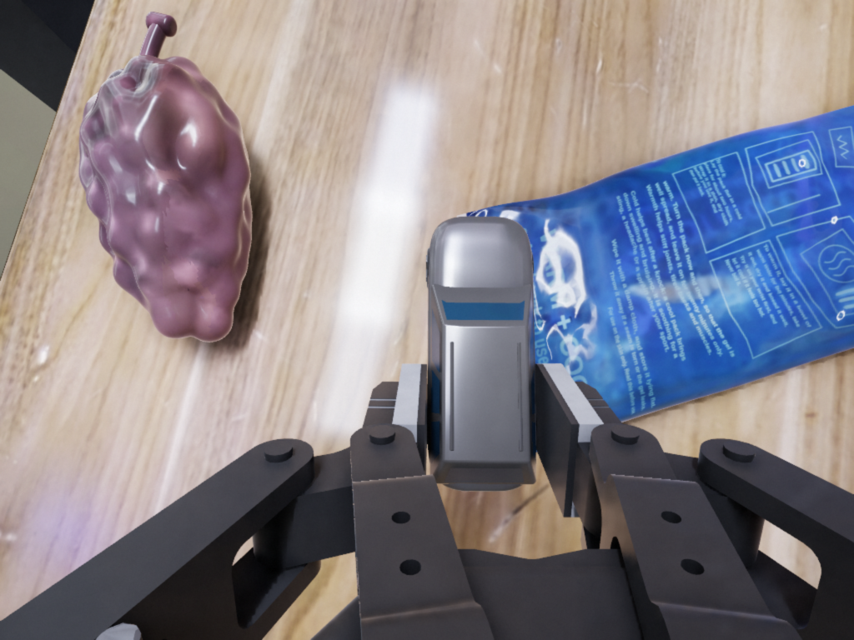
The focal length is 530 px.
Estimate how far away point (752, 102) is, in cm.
27.7
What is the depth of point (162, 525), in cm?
7.5
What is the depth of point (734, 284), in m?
0.248
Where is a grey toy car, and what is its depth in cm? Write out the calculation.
Location: (471, 327)
Edges: (480, 216), (482, 491)
Size in the image = sqrt((482 - 480)**2 + (491 - 216)**2) = 275 px
Real size ~ 7.3 cm
Depth = focal length * real size / size in the image = 530 * 7.3 / 275 = 14.1 cm
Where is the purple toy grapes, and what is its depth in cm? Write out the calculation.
Location: (196, 252)
Edges: (138, 55), (204, 341)
Size in the image = sqrt((204 - 138)**2 + (341 - 55)**2) = 294 px
Real size ~ 12.3 cm
Depth = focal length * real size / size in the image = 530 * 12.3 / 294 = 22.2 cm
